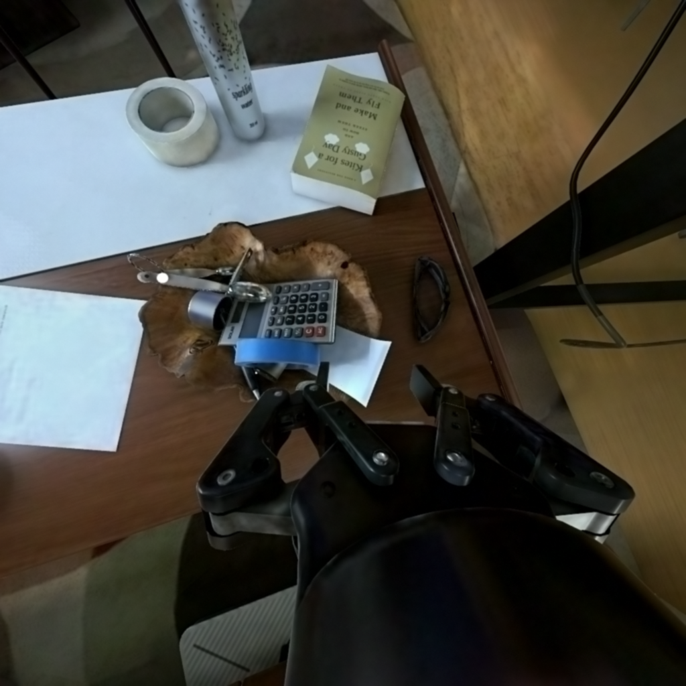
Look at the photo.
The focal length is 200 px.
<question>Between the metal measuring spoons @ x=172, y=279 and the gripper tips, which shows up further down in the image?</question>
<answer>the gripper tips</answer>
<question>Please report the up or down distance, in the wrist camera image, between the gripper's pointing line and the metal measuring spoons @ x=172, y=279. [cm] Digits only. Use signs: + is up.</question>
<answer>6.9</answer>
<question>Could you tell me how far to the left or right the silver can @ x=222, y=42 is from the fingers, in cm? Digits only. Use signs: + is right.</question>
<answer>-16.1</answer>
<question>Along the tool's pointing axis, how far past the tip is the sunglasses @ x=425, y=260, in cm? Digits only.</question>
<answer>18.2</answer>
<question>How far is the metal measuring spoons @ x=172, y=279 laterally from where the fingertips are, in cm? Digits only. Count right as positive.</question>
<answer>-22.5</answer>
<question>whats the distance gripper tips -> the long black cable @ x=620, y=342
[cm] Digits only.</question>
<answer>32.3</answer>
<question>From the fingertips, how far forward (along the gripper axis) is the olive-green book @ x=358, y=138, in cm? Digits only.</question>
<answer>25.8</answer>
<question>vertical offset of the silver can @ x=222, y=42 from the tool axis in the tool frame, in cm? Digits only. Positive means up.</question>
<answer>33.6</answer>
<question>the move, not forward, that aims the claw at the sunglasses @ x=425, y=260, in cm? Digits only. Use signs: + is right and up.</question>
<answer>[10.9, 9.4]</answer>
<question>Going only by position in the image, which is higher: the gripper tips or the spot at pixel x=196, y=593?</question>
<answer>the gripper tips</answer>
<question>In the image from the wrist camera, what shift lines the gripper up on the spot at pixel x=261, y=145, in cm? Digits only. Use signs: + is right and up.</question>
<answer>[-15.5, 28.4]</answer>
